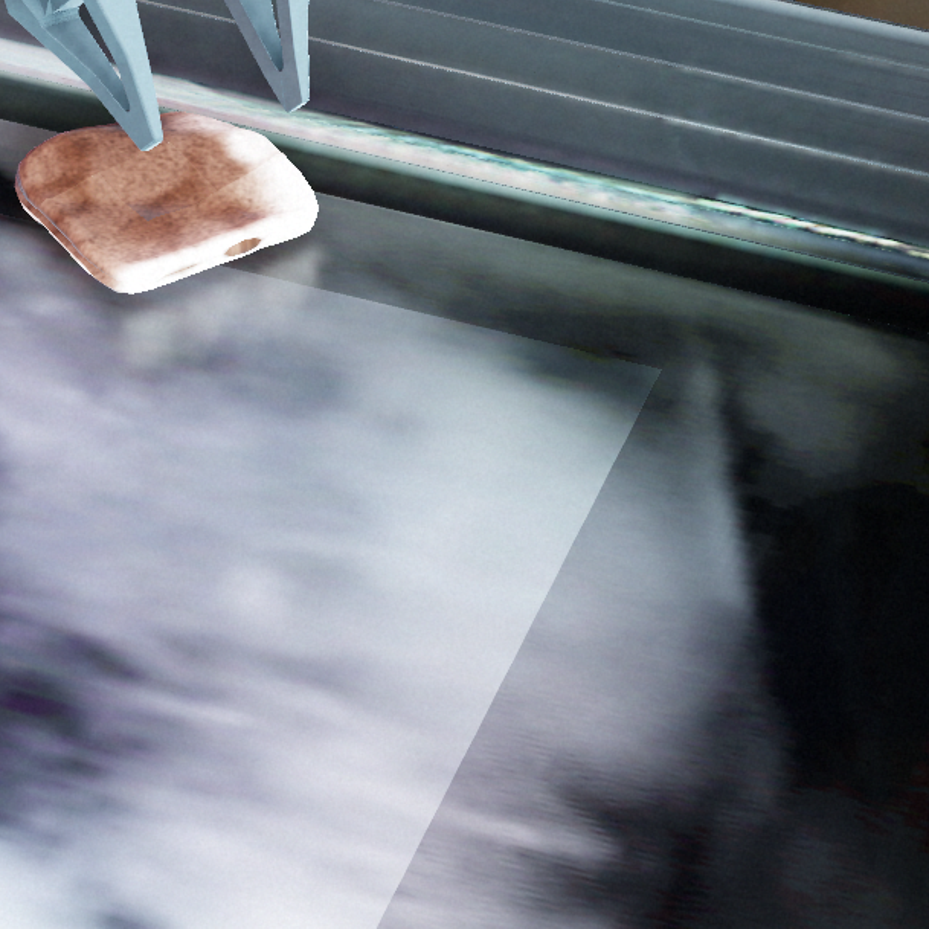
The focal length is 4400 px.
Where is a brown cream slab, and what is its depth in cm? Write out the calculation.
Position in the image: (168, 217)
Edge pixels: (50, 231), (277, 149)
Size in pixels = √((277 - 50)² + (231 - 149)²) = 241 px
Actual size ≈ 8.9 cm
Distance = focal length · actual size / size in pixels = 4400 · 8.9 / 241 = 162.5 cm
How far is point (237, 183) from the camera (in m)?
1.589
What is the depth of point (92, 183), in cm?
158.8
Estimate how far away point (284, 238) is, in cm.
157.6
